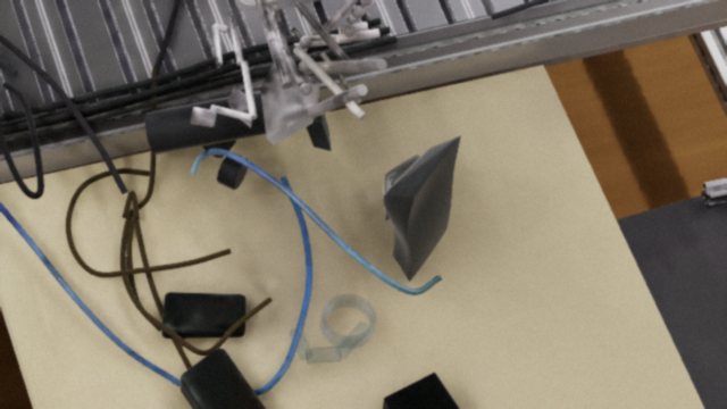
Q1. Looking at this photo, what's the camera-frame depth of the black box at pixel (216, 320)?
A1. 8.6 ft

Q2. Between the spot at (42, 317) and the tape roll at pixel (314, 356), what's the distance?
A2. 0.8 ft

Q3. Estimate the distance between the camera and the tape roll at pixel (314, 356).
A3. 8.6 ft

